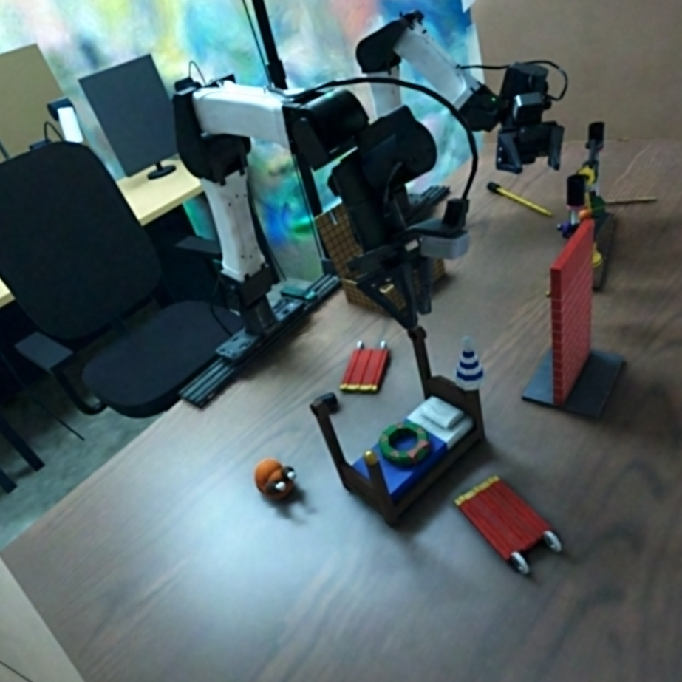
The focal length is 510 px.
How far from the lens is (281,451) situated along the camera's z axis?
790 millimetres

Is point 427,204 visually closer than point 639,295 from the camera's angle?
No

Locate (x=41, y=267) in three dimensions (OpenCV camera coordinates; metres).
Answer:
(-0.920, -0.226, 1.540)

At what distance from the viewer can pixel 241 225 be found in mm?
832

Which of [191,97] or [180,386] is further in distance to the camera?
[180,386]

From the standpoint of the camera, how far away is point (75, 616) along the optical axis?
2.137 feet

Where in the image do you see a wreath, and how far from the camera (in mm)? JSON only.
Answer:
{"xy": [407, 457], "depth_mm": 646}

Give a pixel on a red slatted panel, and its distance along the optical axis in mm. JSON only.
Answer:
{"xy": [500, 527], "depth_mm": 593}

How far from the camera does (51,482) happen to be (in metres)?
1.999

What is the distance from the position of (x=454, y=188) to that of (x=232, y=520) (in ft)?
3.542

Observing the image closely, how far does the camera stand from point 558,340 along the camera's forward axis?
0.648m

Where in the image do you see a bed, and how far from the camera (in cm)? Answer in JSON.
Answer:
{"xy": [457, 419], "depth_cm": 68.9}

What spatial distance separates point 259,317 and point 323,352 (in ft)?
0.458

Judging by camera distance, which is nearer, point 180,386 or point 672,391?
point 672,391

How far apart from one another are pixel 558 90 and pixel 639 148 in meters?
0.271

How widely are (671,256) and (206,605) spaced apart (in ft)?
3.090

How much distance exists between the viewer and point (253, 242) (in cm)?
87.3

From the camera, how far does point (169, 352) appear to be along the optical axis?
1.610 m

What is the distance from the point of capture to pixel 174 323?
175.6 cm

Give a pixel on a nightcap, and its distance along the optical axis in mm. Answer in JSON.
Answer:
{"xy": [467, 368], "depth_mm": 627}

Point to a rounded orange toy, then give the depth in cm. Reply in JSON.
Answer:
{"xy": [268, 476], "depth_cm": 70.7}

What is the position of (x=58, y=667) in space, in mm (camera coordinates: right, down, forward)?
(-298, 344, 540)
